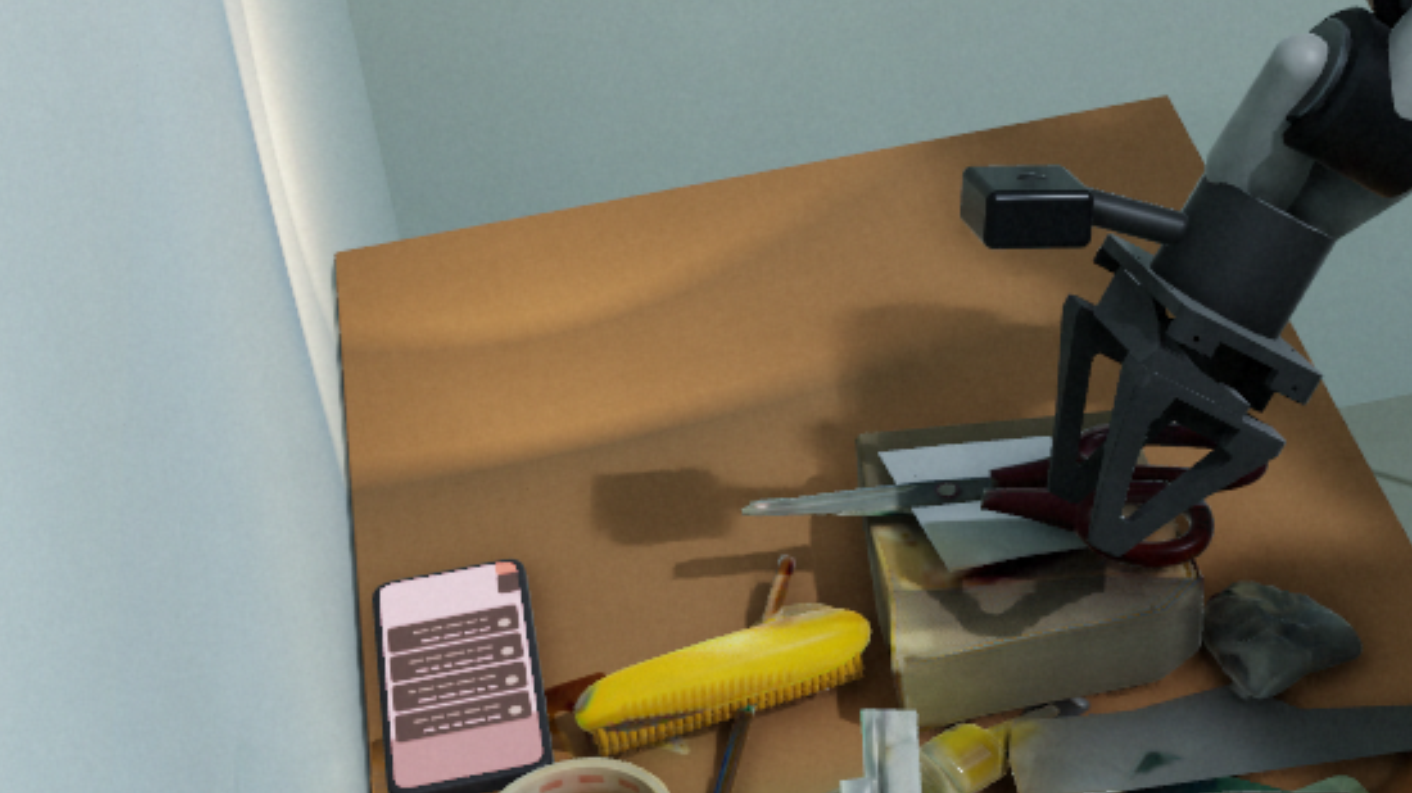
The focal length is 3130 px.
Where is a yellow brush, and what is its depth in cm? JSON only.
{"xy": [827, 648], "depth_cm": 129.8}
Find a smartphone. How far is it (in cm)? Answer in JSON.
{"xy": [450, 630], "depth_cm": 137.5}
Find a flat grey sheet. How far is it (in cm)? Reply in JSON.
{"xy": [1225, 724], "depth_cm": 126.1}
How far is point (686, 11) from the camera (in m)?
2.357
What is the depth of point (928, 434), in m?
1.395
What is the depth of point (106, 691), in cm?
73.2
